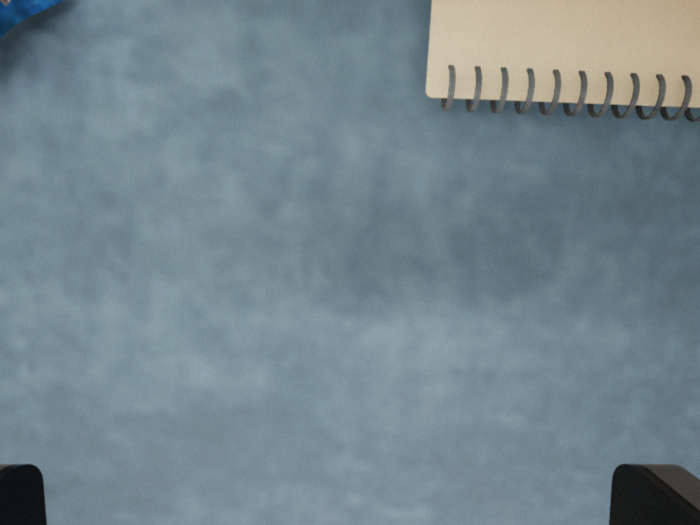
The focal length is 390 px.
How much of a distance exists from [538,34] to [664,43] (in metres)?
0.041

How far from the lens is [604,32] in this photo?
4.92 inches

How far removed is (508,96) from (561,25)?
2.7 centimetres

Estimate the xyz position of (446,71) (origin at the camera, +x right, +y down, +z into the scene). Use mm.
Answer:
(31, -61, 126)

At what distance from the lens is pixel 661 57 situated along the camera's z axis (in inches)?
4.97

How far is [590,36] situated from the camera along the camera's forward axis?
125 millimetres

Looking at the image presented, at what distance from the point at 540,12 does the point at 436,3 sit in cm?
3.3

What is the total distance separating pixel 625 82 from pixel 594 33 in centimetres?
1.9

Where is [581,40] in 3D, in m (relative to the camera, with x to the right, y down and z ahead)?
(0.074, -0.071, 0.125)

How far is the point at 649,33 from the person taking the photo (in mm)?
125

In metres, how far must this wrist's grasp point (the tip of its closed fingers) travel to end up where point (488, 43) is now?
0.132

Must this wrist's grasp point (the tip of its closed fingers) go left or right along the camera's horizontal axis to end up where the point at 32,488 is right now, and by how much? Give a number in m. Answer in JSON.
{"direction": "left", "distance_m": 0.043}

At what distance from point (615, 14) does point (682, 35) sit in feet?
0.075

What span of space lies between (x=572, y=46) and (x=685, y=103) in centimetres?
4.1

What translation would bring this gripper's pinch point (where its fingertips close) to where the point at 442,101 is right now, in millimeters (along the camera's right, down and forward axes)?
(35, -93, 68)

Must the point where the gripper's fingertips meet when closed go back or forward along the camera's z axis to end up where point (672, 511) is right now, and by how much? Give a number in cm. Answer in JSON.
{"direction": "back", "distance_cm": 1.7}

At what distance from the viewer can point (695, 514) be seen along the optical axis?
0.148 ft

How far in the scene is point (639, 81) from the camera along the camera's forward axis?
0.125 m

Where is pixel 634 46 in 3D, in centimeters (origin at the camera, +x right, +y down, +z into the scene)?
(9.1, -6.9, 12.6)

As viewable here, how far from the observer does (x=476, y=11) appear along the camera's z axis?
0.124 meters

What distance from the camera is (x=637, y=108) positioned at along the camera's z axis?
13.4 cm

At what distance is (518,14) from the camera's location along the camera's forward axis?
0.124m
